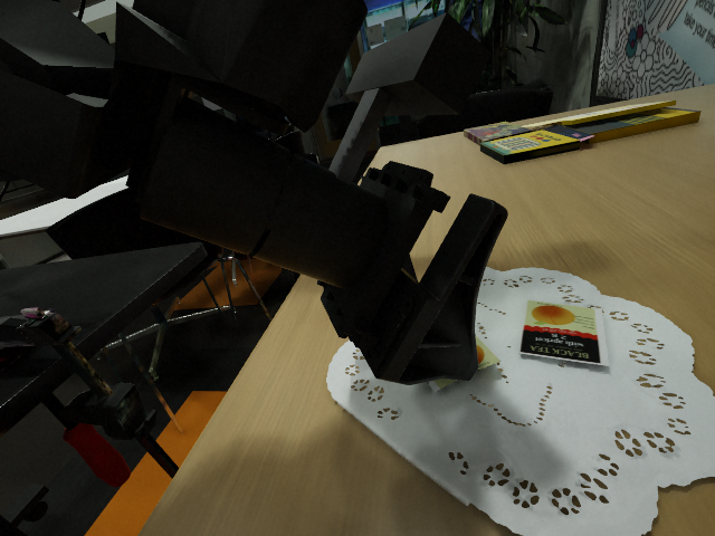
> How far is the yellow carton at [629, 111] located from the white doily at [590, 428], in cm? Leave out the unit.
75.1
> The yellow carton at [629, 111] is it farther from camera than the white doily at [590, 428]? Reply YES or NO.
YES
> Depth estimate for the spot at pixel [160, 482], please. Measure in cm. Leave out the unit.
105.6
> 10 cm: is the spot at pixel [698, 461] farther than that from the camera? Reply YES or NO.
YES
> Let me know the depth of the yellow box at [503, 150]. Measure in cm. Leave out the unit.
68.6
